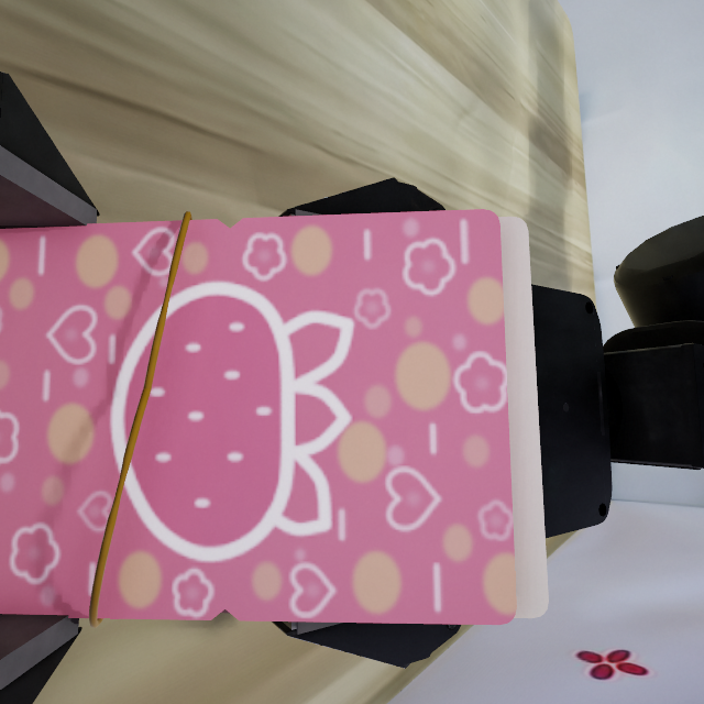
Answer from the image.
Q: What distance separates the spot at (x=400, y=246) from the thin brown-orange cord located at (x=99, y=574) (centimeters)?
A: 10.1 centimeters
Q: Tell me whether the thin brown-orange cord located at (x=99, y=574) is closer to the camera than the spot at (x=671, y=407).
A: yep
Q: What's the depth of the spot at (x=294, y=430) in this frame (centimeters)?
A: 12.6 centimeters
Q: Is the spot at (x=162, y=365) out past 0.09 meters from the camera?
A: yep
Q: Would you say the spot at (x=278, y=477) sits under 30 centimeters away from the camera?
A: yep
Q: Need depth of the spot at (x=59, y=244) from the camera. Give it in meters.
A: 0.136 meters
